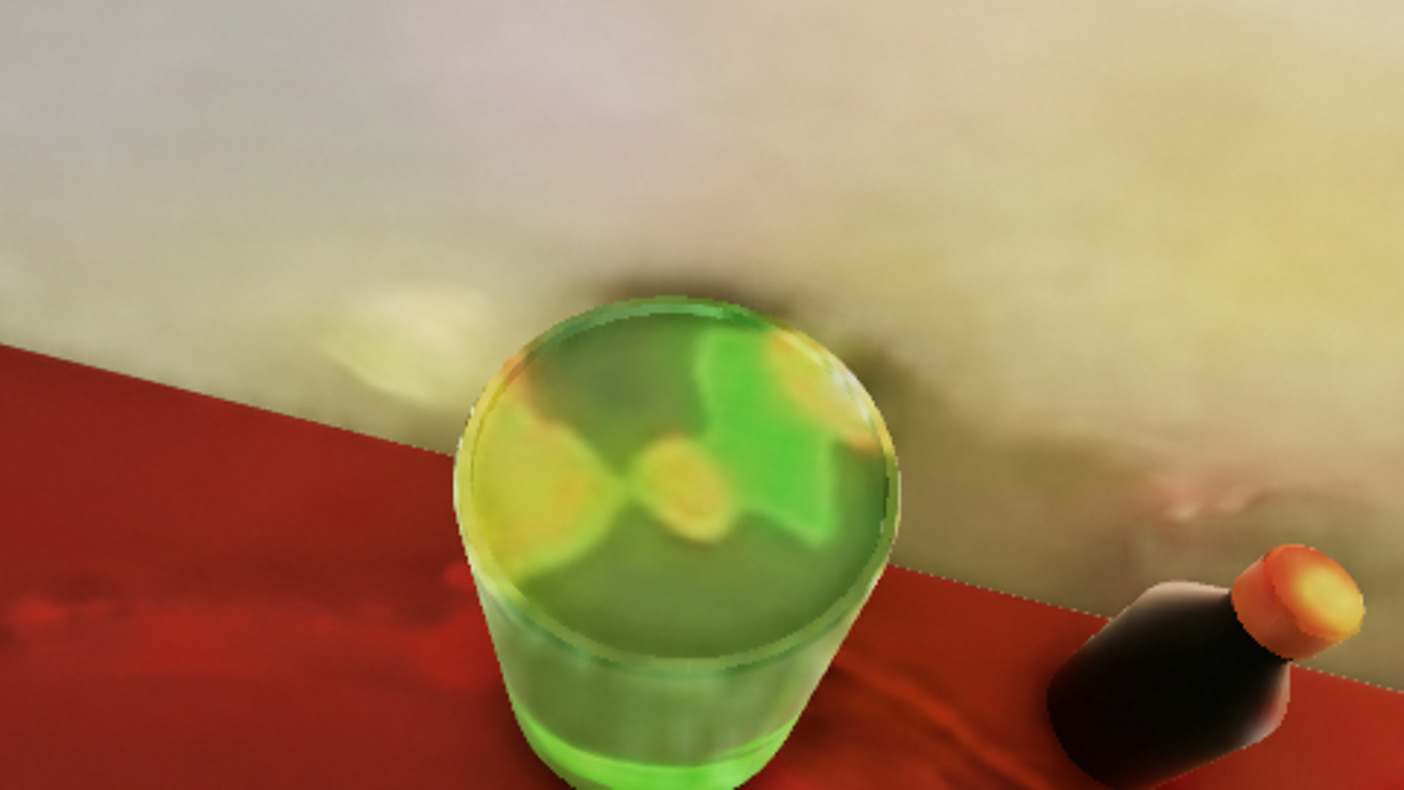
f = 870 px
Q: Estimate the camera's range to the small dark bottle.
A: approximately 195 millimeters
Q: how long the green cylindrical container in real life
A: approximately 111 millimeters
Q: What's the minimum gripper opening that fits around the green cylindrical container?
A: approximately 77 millimeters
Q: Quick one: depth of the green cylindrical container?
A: approximately 148 millimeters
